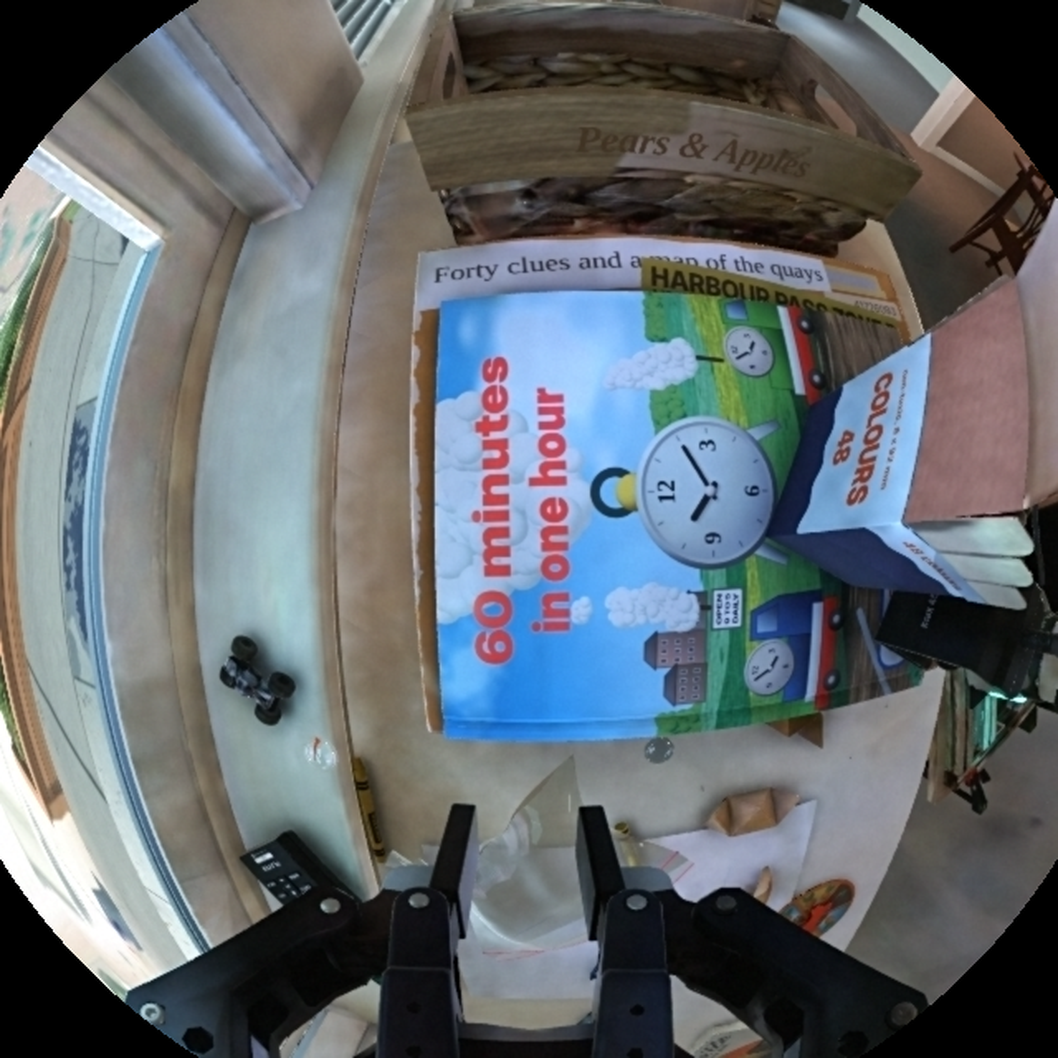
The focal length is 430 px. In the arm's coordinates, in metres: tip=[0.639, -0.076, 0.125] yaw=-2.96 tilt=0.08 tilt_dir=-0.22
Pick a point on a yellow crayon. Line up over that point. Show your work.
Yellow crayon: at (359, 764)
Where the gripper would land: (540, 734)
Gap right in the image ~ -0.118 m
Gap up in the image ~ -0.057 m
Image right, in the arm's axes = (cos(yaw), sin(yaw)) = (cos(-2.96), sin(-2.96)) = (-0.984, -0.181)
Image up, in the arm's axes = (-sin(yaw), cos(yaw)) = (0.181, -0.984)
Move = gap right * image right + gap up * image up = -0.118 * (-0.984, -0.181) + (-0.057) * (0.181, -0.984) = (0.106, 0.077) m
Goal = tip + move = (0.639, -0.076) + (0.106, 0.077) = (0.745, 0.001) m
Length of the move = sqrt(0.106**2 + 0.077**2) = 0.131 m
Already lined up (within 0.02 m)? 0.131 >= 0.02, so no
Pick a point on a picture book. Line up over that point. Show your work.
Picture book: at (643, 610)
Where the gripper would land: (540, 734)
Gap right in the image ~ 0.043 m
Gap up in the image ~ 0.060 m
Image right, in the arm's axes = (cos(yaw), sin(yaw)) = (cos(-2.96), sin(-2.96)) = (-0.984, -0.181)
Image up, in the arm's axes = (-sin(yaw), cos(yaw)) = (0.181, -0.984)
Move = gap right * image right + gap up * image up = 0.043 * (-0.984, -0.181) + 0.060 * (0.181, -0.984) = (-0.031, -0.067) m
Goal = tip + move = (0.639, -0.076) + (-0.031, -0.067) = (0.608, -0.143) m
Length of the move = sqrt((-0.031)**2 + (-0.067)**2) = 0.074 m
Already lined up (within 0.02 m)? 0.074 >= 0.02, so no
